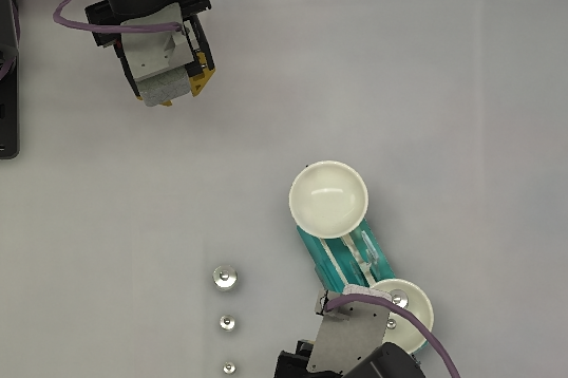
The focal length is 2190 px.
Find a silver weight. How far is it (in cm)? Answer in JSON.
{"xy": [227, 283], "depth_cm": 202.5}
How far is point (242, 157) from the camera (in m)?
2.070
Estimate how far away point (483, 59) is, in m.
2.079
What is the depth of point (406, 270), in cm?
204.4
